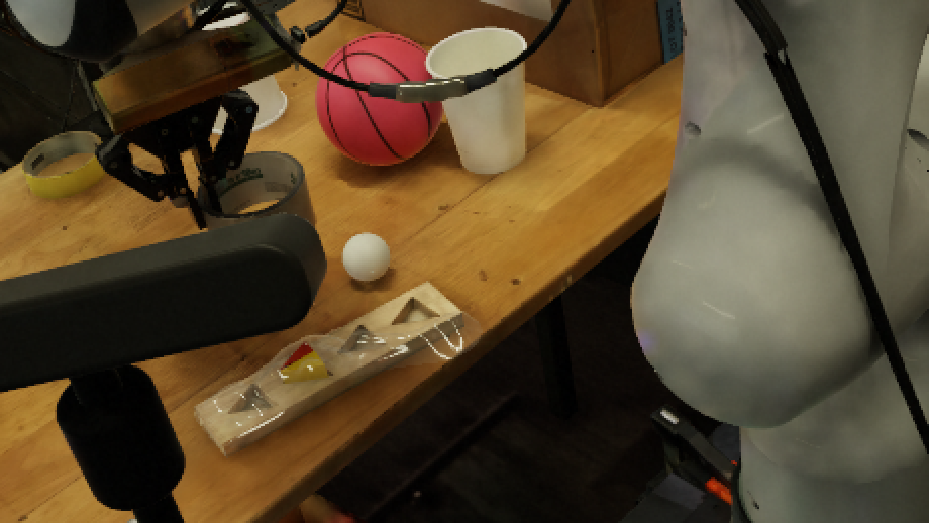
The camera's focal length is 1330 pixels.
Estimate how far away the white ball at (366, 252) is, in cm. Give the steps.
Physical size ~ 3.8 cm
Edge pixels: (366, 234), (366, 280)
Apparent size = 280 - 234 = 46 px
Depth = focal length * physical size / apparent size = 1330 * 3.8 / 46 = 109.9 cm
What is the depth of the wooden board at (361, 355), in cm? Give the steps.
Physical size ~ 21.8 cm
Edge pixels: (202, 429), (460, 310)
Apparent size = sqrt((460 - 202)**2 + (429 - 310)**2) = 284 px
Depth = focal length * physical size / apparent size = 1330 * 21.8 / 284 = 102.1 cm
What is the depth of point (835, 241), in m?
0.546
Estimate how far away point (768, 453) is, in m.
0.696
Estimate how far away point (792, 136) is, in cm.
54.1
